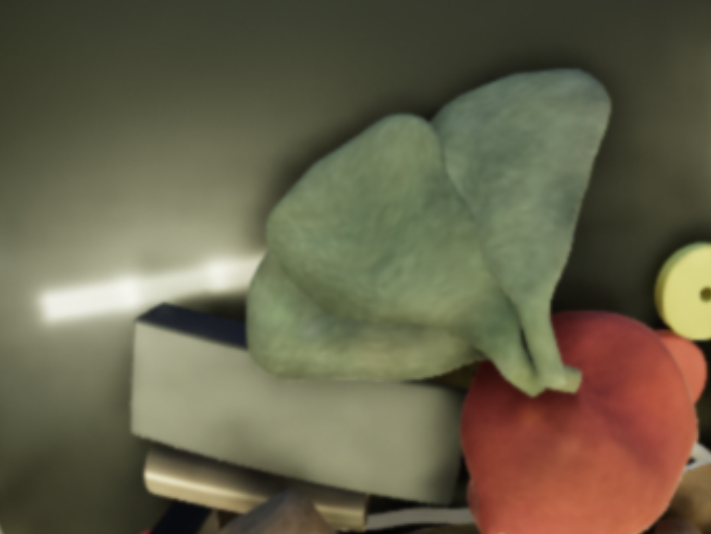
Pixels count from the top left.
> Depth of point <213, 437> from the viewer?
0.228 m
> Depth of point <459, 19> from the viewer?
0.211 m
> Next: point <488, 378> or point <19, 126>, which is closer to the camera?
Point <488, 378>
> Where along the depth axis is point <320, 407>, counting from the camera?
0.219 m
